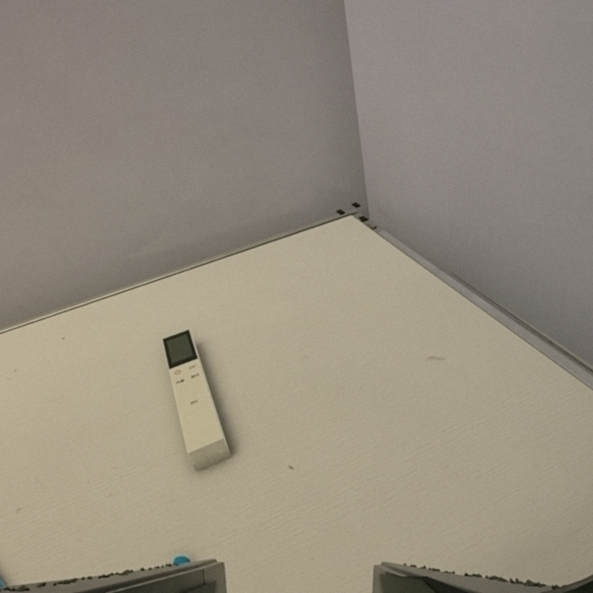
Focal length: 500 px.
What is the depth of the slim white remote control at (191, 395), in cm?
38.9
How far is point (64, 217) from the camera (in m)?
0.586
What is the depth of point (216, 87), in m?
0.590
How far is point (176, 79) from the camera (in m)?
0.569
